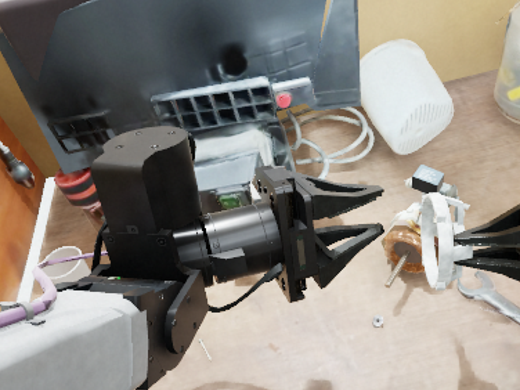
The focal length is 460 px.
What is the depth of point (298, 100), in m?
0.603
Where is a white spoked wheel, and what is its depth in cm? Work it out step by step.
Location: (447, 245)
Opposite edges: (444, 196), (448, 283)
Apparent span = √((448 − 444)² + (283 − 196)²) = 87 px
Real span ≈ 7.6 cm
Depth = focal length × real span / apparent span = 460 × 7.6 / 87 = 40.2 cm
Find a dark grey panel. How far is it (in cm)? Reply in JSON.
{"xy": [111, 39], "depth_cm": 54.7}
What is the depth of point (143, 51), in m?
0.558
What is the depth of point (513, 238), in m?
0.368
